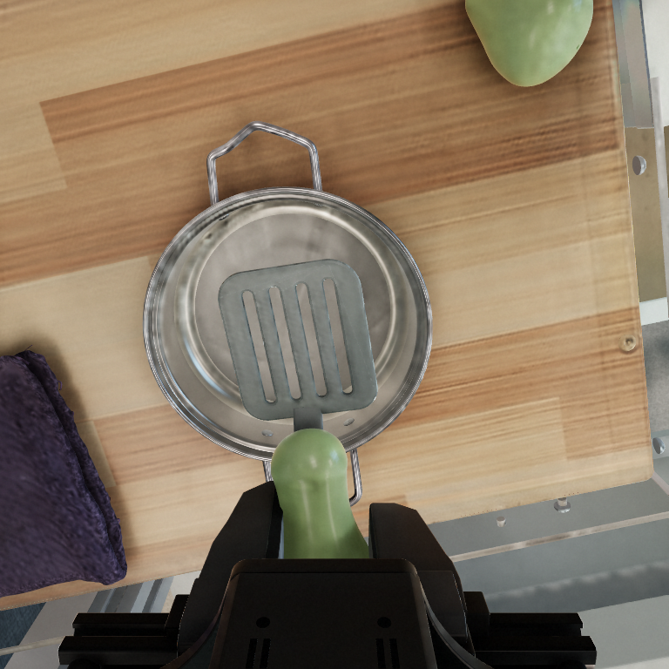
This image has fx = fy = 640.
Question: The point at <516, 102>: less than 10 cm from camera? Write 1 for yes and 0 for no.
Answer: 0

